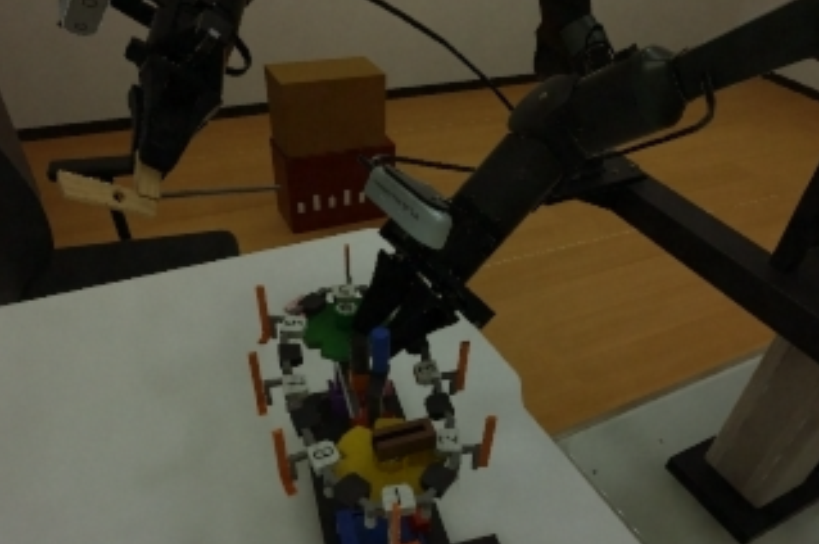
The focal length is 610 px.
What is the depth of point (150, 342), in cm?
76.7
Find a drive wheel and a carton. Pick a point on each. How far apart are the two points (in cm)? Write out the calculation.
Drive wheel: at (358, 455), depth ≈ 46.5 cm
Carton: at (324, 124), depth ≈ 211.1 cm
Offset across the image ≈ 95.7 cm
Depth offset = 211.1 - 46.5 = 164.6 cm
Straight-line distance = √(offset across the image² + depth offset²) = √(95.7² + 164.6²) = 190.4 cm
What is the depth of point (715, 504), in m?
1.018
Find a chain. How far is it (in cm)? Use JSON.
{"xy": [388, 501], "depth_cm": 42.5}
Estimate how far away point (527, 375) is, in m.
1.850
